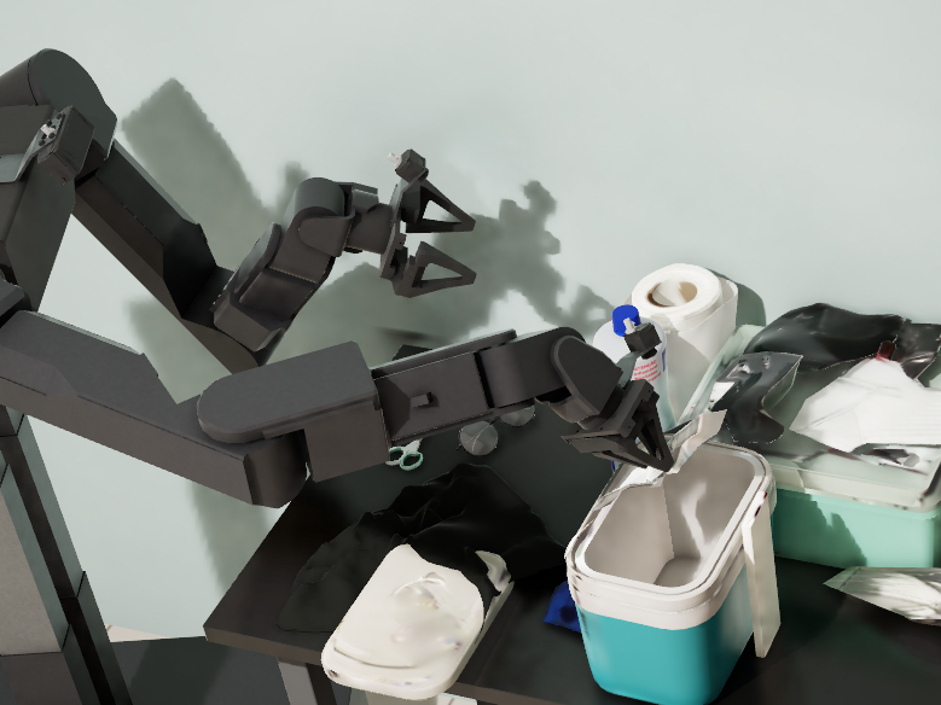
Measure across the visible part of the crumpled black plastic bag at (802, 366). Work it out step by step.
Real span ≈ 26.1 cm
Endpoints: (708, 407), (906, 322)
Span in the image = sqrt((906 - 708)^2 + (407 - 322)^2) = 215 px
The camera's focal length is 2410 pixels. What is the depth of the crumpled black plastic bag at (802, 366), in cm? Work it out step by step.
Distance = focal length * real span / span in the image = 2410 * 26.1 / 215 = 292.6 cm
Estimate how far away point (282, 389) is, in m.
2.274
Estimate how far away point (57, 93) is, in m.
2.690
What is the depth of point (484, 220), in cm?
296.8
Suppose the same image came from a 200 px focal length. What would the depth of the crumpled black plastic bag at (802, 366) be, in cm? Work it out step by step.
Distance = focal length * real span / span in the image = 200 * 26.1 / 215 = 24.3 cm
